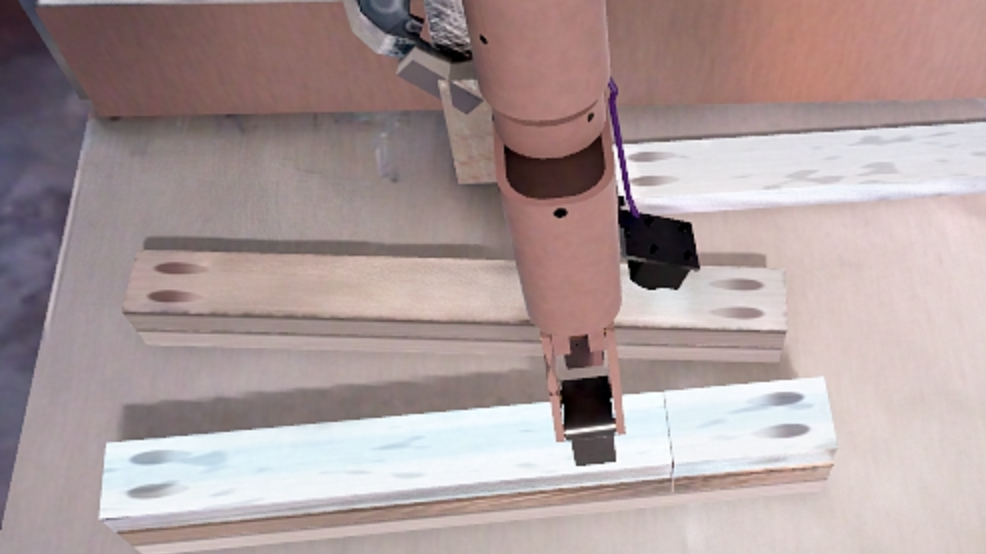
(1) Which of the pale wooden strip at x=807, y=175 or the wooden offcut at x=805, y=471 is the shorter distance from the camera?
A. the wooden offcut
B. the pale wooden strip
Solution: A
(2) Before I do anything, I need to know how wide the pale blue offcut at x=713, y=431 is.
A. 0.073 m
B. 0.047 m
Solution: B
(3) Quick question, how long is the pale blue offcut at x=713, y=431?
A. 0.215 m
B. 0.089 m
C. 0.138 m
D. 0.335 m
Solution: B
